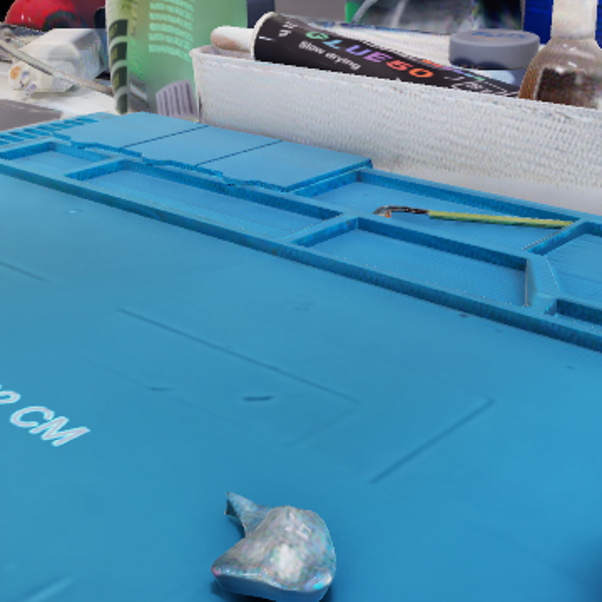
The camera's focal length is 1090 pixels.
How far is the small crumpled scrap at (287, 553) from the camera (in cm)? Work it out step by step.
Physical size ≈ 1.7 cm
Opposite edges: (236, 543), (335, 563)
Apparent size = sqrt((335 - 236)^2 + (563 - 543)^2) = 101 px
Depth = focal length * physical size / apparent size = 1090 * 1.7 / 101 = 18.3 cm
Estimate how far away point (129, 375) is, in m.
0.255
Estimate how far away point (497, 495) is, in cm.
20.6
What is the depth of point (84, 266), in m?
0.324
